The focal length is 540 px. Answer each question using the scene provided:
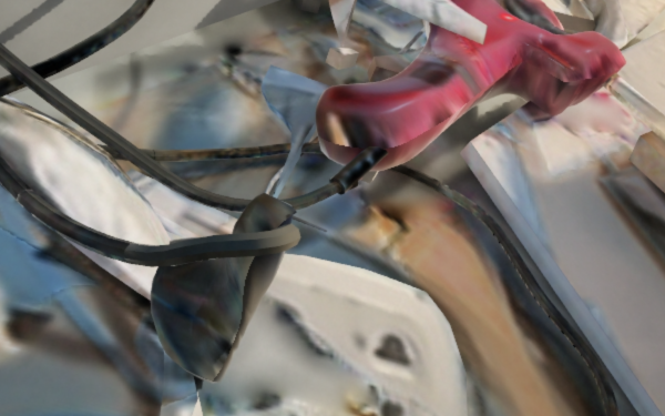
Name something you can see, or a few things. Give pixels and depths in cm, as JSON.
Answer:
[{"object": "pink hot glue gun", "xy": [536, 47], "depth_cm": 19.2}]

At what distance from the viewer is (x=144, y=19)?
191mm

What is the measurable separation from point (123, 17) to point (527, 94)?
14.7 centimetres

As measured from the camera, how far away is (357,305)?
0.484 ft

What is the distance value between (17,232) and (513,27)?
0.563 feet

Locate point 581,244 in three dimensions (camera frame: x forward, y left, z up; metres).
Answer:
(0.178, -0.083, -0.012)

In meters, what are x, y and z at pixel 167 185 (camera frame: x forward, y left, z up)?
(0.134, 0.041, 0.006)

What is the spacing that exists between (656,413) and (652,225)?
0.226 feet

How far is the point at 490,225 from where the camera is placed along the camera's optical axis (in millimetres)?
196

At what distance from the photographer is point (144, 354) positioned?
0.388 ft

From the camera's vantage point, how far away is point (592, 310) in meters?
0.165

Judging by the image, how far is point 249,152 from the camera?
183mm

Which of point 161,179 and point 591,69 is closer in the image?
point 161,179

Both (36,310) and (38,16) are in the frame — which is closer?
(36,310)

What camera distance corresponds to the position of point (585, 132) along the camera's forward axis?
0.690 ft

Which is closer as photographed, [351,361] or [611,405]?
[351,361]

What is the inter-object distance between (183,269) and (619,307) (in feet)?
0.446

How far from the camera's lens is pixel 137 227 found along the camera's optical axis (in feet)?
0.407
